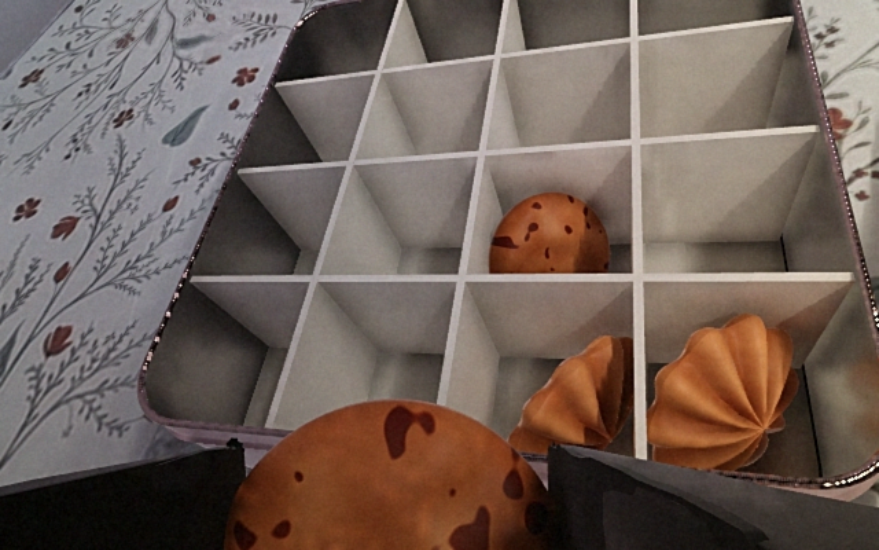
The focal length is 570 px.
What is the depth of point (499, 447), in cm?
6.7
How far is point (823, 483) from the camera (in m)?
0.104
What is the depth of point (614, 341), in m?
0.140
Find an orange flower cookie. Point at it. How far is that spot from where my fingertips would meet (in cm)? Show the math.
Where the fingertips would meet: at (396, 505), depth ≈ 7.3 cm
Orange flower cookie: at (724, 367), depth ≈ 13.0 cm
Forward = object depth - fingertip depth = 13.0 - 7.3 = 5.7 cm
Right of the fingertips ≈ 7.1 cm
Down from the fingertips ≈ -0.8 cm
Straight-line distance = sqrt(forward^2 + right^2 + down^2) = sqrt(5.7^2 + 7.1^2 + (-0.8)^2) = 9.1 cm
